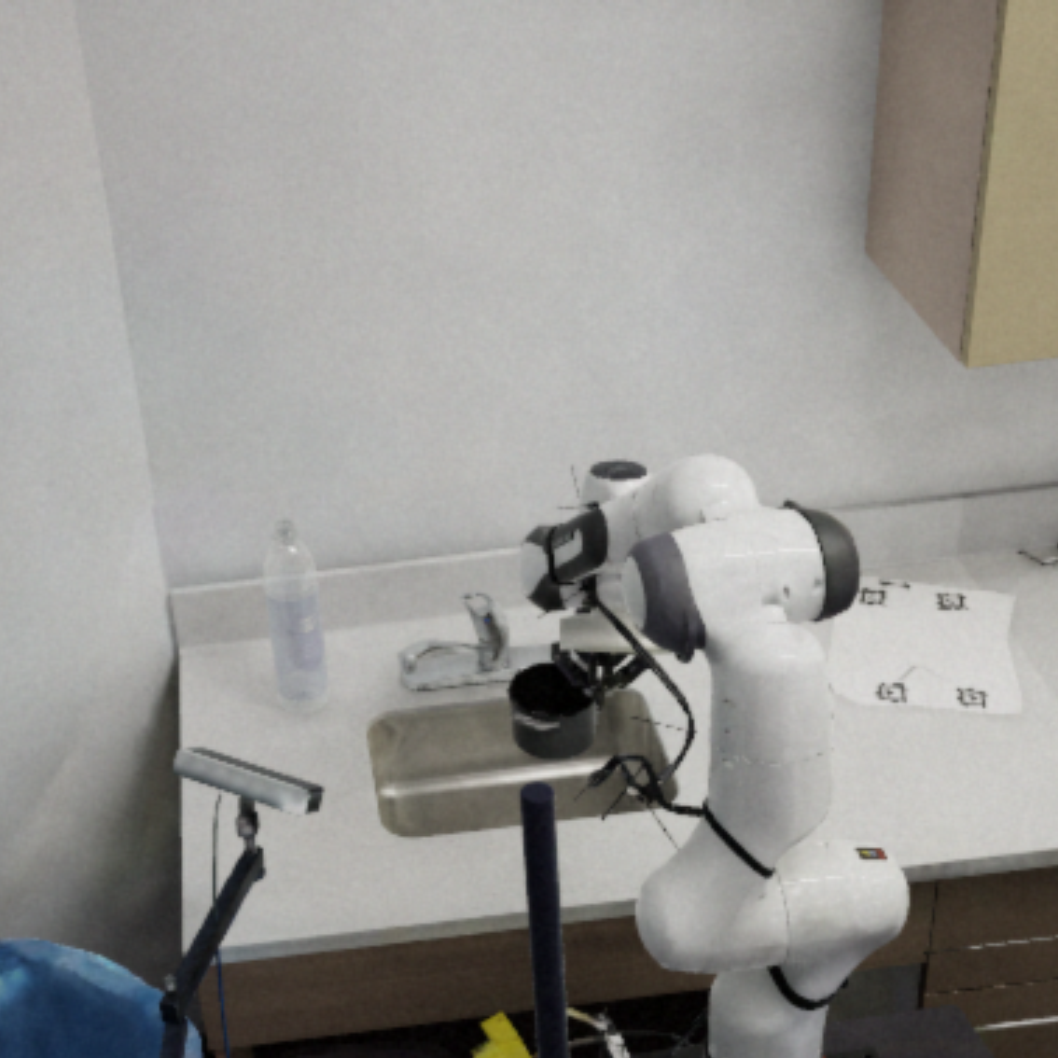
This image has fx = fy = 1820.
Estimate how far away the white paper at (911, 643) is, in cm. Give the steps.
True span ≈ 23.1 cm
Edge pixels: (831, 638), (1010, 651)
Apparent span = √((1010 - 831)² + (651 - 638)²) = 179 px
Distance = focal length × true span / apparent span = 1820 × 23.1 / 179 = 234.9 cm
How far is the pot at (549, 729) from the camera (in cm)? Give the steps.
True span ≈ 10.8 cm
Edge pixels: (509, 712), (596, 712)
Apparent span = 596 - 509 = 87 px
Distance = focal length × true span / apparent span = 1820 × 10.8 / 87 = 225.9 cm
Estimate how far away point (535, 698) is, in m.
2.372
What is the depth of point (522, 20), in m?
2.214
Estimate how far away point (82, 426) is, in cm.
239.5
